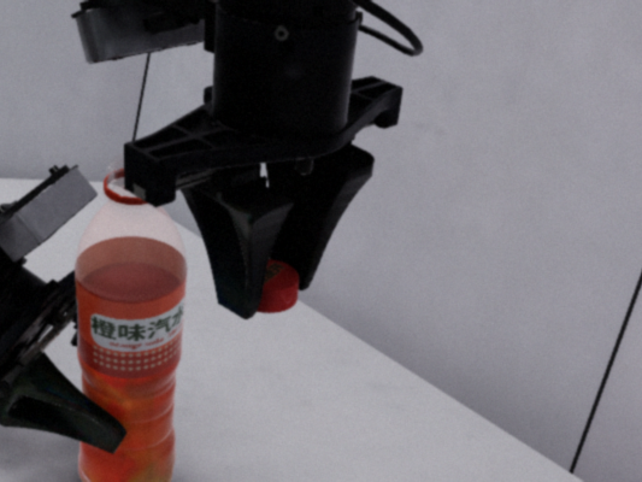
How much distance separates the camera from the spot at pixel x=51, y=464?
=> 58.4 cm
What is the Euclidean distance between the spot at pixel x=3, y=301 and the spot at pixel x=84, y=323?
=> 5.8 cm
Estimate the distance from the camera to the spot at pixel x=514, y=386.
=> 84.2 cm
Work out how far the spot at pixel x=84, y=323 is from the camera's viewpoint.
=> 47.8 cm
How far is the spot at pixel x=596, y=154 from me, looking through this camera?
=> 77.5 cm
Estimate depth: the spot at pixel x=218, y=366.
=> 79.1 cm
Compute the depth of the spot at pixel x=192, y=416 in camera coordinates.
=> 69.3 cm
